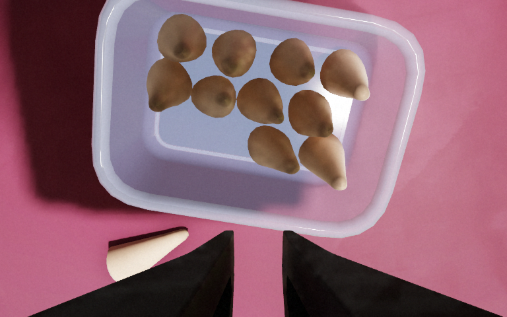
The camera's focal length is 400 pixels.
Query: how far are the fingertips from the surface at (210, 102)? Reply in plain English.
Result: 5.4 cm away.
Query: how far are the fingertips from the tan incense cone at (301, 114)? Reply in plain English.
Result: 5.6 cm away.
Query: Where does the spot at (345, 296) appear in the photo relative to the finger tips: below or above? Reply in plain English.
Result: In the photo, the spot at (345, 296) is below the finger tips.
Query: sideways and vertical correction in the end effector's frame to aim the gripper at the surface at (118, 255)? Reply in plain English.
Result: The in-plane displacement from the gripper axis to the surface at (118, 255) amounts to 6.3 cm to the left and 3.7 cm down.
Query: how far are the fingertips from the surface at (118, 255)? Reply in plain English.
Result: 9.0 cm away.
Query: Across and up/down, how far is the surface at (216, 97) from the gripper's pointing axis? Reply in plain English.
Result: Shift 1.4 cm to the left and 4.1 cm up.
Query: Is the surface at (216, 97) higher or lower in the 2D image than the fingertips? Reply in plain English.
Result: The surface at (216, 97) is higher in the 2D image.
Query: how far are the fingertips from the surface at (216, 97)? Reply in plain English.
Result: 5.1 cm away.
